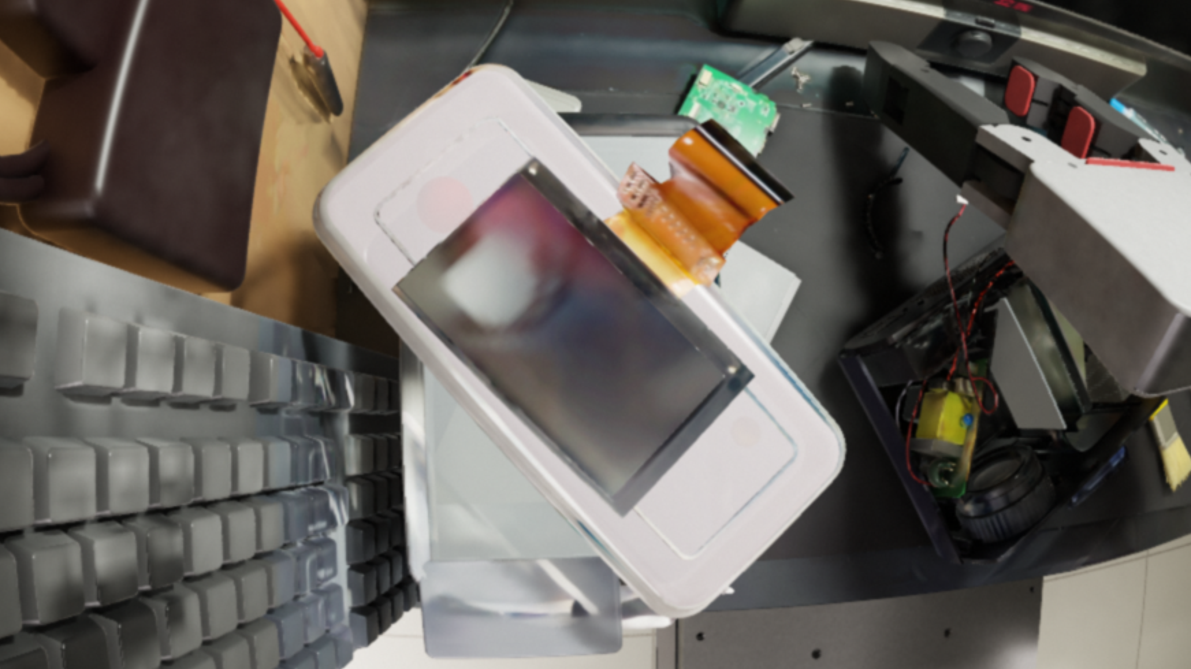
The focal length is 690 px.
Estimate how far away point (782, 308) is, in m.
0.424
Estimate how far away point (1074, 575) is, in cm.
120.1
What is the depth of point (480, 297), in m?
0.203
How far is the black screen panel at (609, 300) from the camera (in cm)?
19.7
